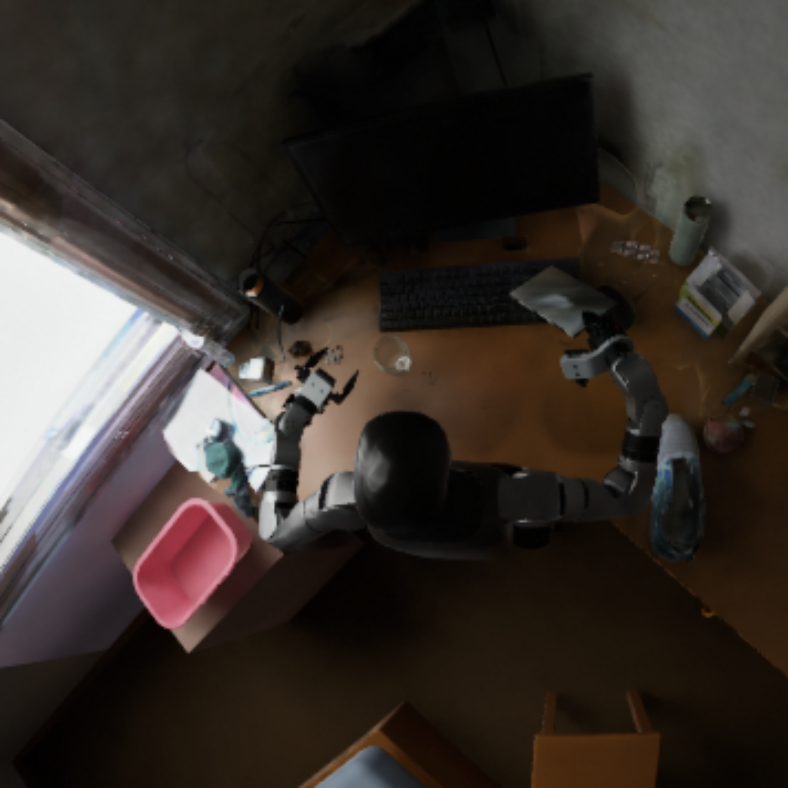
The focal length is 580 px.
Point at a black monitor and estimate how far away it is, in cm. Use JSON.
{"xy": [421, 147], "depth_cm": 96.4}
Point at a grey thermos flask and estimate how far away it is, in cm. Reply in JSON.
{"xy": [687, 222], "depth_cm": 96.2}
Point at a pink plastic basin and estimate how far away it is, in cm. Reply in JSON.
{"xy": [160, 578], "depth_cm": 132.8}
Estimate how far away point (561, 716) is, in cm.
154.4
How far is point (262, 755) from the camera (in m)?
1.72
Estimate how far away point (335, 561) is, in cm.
173.6
